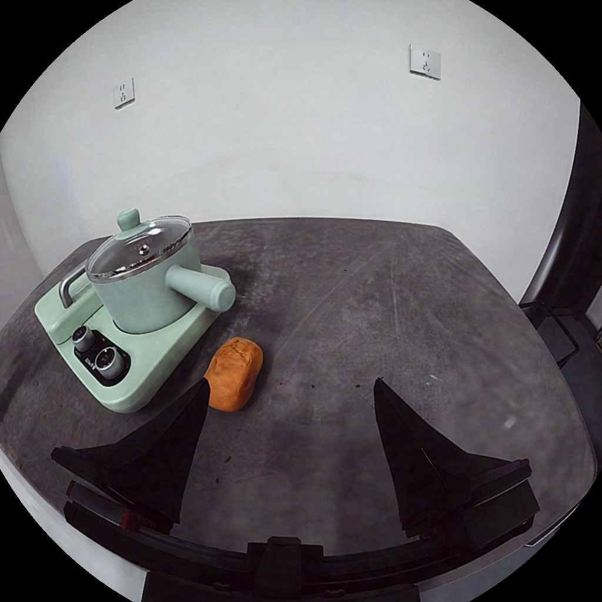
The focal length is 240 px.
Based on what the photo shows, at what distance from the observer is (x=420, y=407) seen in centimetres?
23.1

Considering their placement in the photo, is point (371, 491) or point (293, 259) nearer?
point (371, 491)

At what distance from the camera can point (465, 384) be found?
0.806 ft

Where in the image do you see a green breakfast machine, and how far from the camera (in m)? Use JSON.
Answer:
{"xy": [113, 382], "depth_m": 0.190}

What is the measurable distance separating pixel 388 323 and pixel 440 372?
107 millimetres

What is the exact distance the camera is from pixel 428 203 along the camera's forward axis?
61.5 cm

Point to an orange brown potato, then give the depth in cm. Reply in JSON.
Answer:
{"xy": [226, 373], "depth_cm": 21.4}

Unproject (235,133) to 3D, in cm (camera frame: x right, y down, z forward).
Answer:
(-17.6, -45.1, 51.1)

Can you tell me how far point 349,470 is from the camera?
0.610 ft

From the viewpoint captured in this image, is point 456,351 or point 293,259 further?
point 293,259

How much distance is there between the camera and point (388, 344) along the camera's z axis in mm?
306

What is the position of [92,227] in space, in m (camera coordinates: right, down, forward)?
(-0.848, -0.298, 0.671)

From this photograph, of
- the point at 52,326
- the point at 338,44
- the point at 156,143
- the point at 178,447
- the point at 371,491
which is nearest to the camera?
the point at 178,447

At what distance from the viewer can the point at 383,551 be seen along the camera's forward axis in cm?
4.0

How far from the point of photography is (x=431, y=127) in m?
0.464

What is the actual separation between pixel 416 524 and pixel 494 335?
37.4 centimetres

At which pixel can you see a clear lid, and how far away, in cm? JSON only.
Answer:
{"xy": [164, 235], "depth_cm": 23.2}

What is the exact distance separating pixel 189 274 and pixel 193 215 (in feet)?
1.837

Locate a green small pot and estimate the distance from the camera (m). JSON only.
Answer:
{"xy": [135, 289], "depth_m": 0.211}

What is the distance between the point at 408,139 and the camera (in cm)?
49.9

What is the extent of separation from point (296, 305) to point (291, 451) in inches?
8.66
